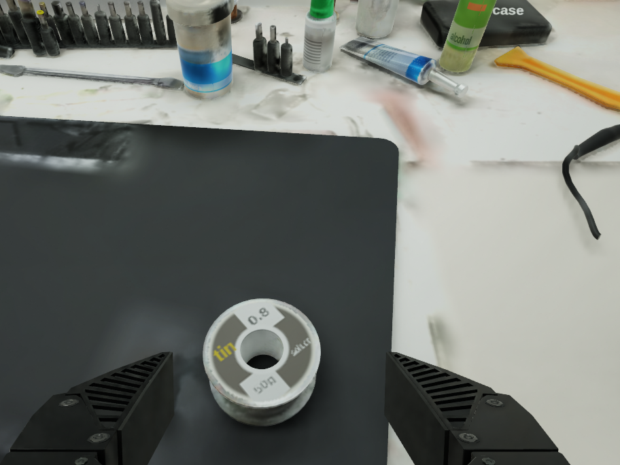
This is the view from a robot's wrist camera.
Tell me whether the green capped dropper bottle at (317, 49) is above or below the gripper axis in the wrist view, and how far. I need it in cm. Answer in JSON. Count up as positive.

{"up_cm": 21.2}

How much lateral travel brings the tool tip in line with the green capped dropper bottle at (317, 49)? I need it in cm. Answer in JSON. Count right as positive.

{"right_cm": 3.7}

What offset, measured in the gripper's frame, separates the fingertips from the jar at (209, 48)? I need it in cm. Answer in JSON. Use signs: + is right and up and forward.

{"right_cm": -5.3, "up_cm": 19.8, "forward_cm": 18.4}

Robot, how far forward along the approach axis is the small glue tube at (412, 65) from your fingertips? I need it in cm. Answer in JSON.

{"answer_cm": 22.0}

left or right of the jaws: the yellow scraper
Answer in JSON.

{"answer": "right"}

